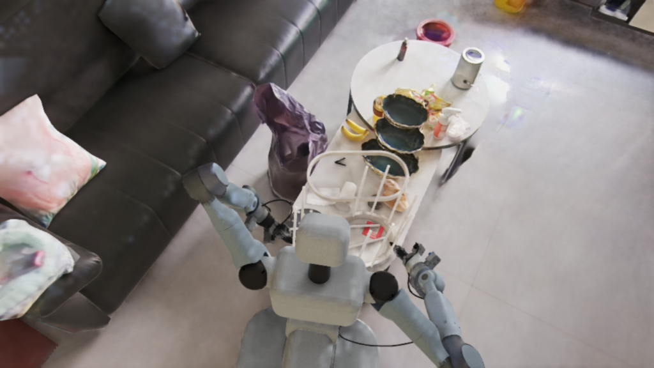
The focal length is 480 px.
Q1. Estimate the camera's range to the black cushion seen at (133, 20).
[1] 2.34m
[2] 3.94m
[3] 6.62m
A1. [1] 2.34m

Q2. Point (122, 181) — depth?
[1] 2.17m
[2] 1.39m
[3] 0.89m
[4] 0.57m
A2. [1] 2.17m

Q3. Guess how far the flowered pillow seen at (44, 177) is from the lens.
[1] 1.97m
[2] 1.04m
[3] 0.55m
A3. [1] 1.97m

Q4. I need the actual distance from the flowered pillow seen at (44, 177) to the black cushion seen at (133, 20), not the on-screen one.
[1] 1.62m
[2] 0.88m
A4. [2] 0.88m

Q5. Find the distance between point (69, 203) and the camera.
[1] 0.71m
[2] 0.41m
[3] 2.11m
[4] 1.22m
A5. [3] 2.11m

